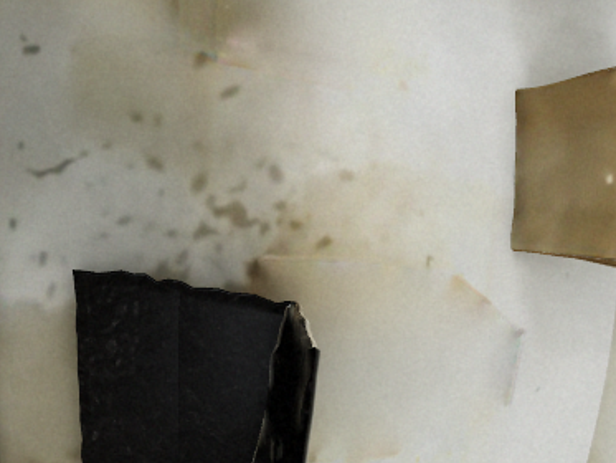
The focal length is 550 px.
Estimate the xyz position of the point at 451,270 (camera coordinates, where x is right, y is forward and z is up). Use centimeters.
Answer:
(9.0, 33.4, -2.4)

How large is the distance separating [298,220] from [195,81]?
9.0 centimetres

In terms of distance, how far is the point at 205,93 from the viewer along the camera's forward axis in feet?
0.870

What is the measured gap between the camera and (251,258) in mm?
284

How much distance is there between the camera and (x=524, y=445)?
1.242ft

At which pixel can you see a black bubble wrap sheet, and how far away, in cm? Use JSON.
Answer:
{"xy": [185, 374], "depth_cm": 24.5}

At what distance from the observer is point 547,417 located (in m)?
0.386

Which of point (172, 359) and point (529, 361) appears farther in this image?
point (529, 361)

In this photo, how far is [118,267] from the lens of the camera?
25.7cm

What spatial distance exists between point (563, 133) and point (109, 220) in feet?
0.871

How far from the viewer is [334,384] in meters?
0.307

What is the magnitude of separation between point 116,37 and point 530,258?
0.298 m

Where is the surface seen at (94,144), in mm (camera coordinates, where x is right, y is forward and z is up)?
(-102, 247, 42)

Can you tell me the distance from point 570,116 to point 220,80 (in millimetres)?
207

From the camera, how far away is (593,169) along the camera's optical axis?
28.5cm

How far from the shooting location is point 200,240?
0.273 metres

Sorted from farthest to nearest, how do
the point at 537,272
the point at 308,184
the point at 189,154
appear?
the point at 537,272 > the point at 308,184 > the point at 189,154

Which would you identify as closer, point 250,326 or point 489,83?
point 250,326
